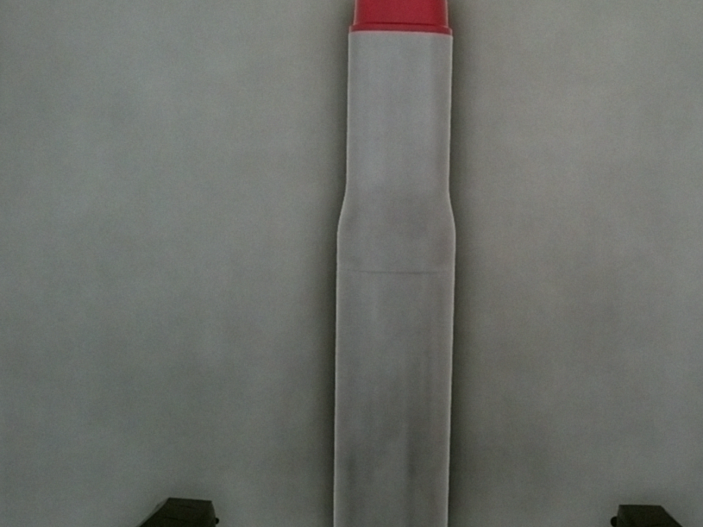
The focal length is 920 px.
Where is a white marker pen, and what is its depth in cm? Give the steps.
Pixel: (404, 380)
Endpoints: (334, 425), (450, 426)
Size in pixels = sqrt((450 - 334)^2 + (426 - 425)^2) = 116 px
True size ≈ 1.6 cm
Distance from the camera = focal length * true size / size in pixels = 920 * 1.6 / 116 = 12.7 cm
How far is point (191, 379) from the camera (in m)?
0.139
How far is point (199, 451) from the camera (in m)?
0.141
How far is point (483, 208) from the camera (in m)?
0.137
